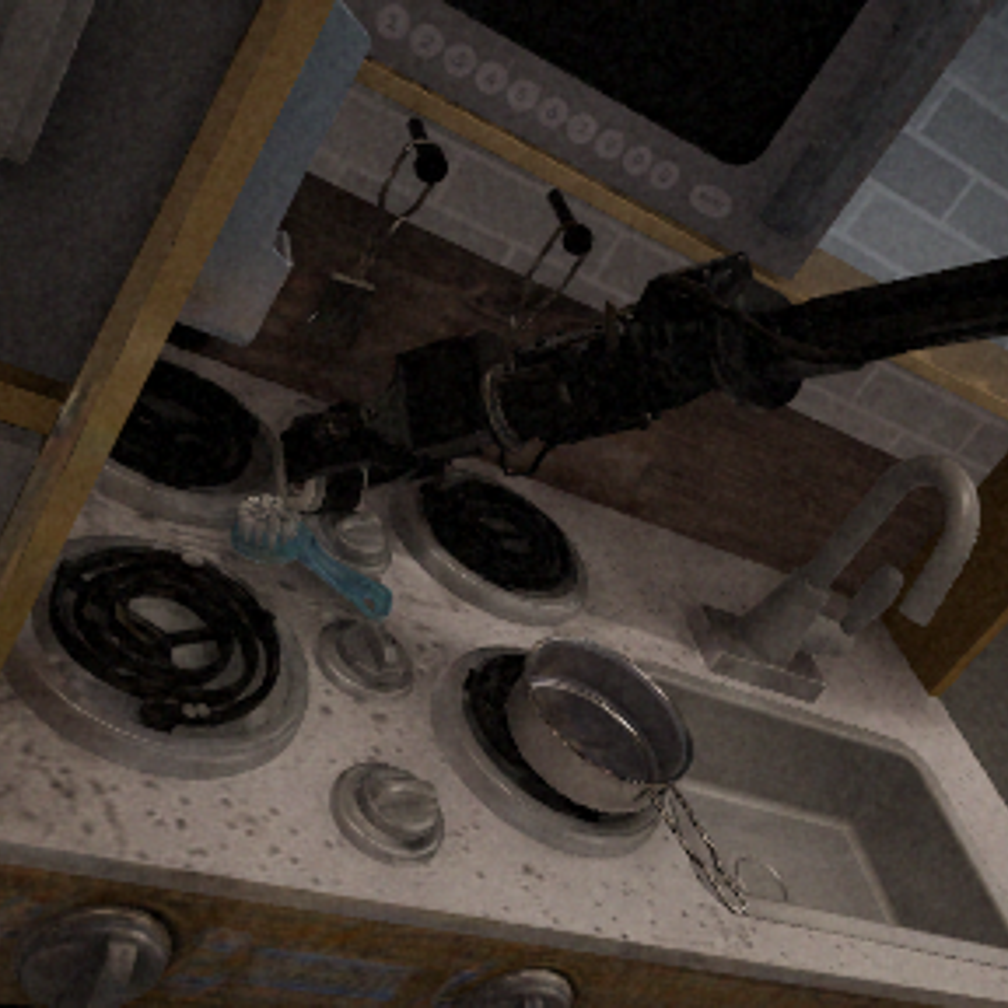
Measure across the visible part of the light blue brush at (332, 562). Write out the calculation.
Physical span ≈ 9.1 cm
Edge pixels: (238, 516), (391, 591)
Span in pixels = sqrt((391 - 238)^2 + (591 - 516)^2) = 170 px
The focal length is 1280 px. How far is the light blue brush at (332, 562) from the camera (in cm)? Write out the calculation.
Distance = focal length * physical span / span in pixels = 1280 * 9.1 / 170 = 68.5 cm
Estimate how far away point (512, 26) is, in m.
0.556
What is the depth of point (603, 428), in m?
0.561
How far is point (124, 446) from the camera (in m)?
0.627
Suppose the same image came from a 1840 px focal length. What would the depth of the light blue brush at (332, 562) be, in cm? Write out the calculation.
Distance = focal length * physical span / span in pixels = 1840 * 9.1 / 170 = 98.5 cm
